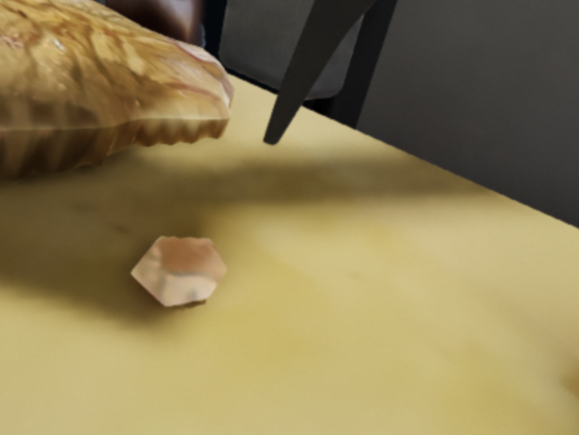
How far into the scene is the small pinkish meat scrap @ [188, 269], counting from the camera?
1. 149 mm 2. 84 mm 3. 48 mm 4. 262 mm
1
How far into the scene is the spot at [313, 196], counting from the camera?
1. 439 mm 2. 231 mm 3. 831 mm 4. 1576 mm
2
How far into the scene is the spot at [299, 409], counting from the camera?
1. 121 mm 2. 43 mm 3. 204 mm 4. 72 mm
1
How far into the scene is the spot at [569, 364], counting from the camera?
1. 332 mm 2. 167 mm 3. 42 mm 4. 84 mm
2
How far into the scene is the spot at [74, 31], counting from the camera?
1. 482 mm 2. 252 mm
2
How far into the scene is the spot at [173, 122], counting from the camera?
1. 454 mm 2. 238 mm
2
